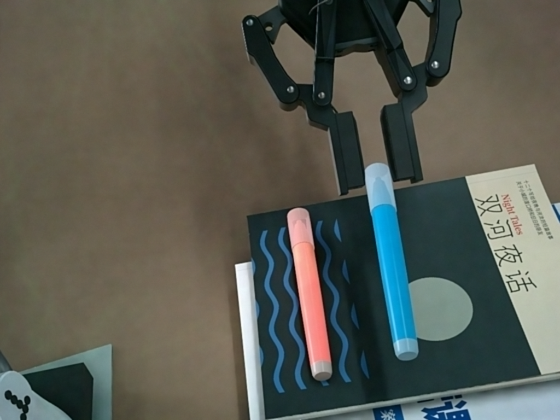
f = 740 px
Q1. Answer this for the image: pixel (x=211, y=279) closer to the camera than the orange marker at (x=313, y=293)?
A1. No

Q2. In three-dimensional space, how far apart are the blue marker at (x=391, y=287) and the orange marker at (x=313, y=293)?
A2. Approx. 8.0 centimetres

Q3. which one is more distant pixel (x=146, y=381) or the blue marker at (x=391, y=287)
A3. Pixel (x=146, y=381)

